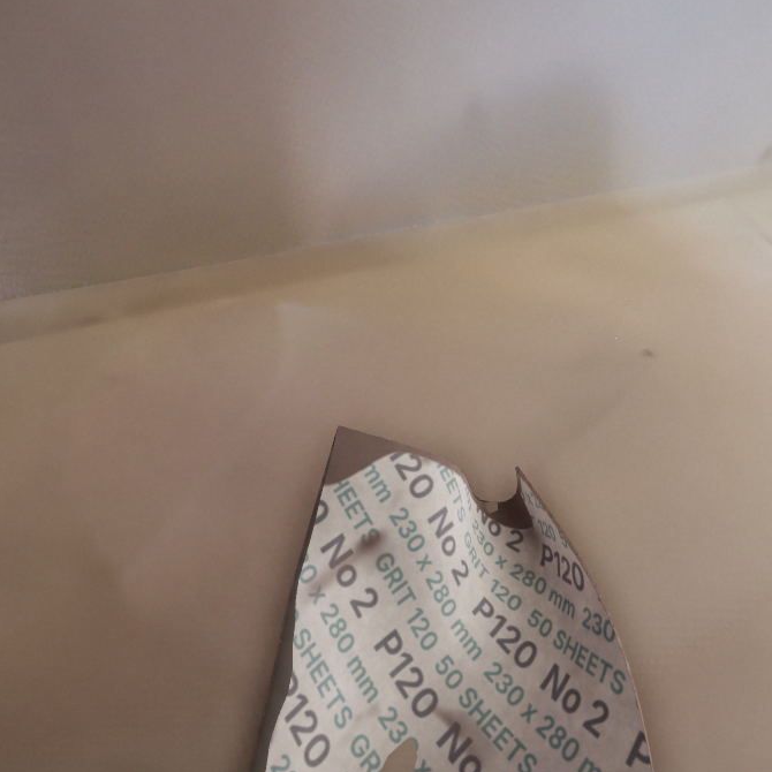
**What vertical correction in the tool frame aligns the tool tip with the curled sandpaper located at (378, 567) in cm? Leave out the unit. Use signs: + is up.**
+3

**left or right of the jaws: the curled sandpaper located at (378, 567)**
left

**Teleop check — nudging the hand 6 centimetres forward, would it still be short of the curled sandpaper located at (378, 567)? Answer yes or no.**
no

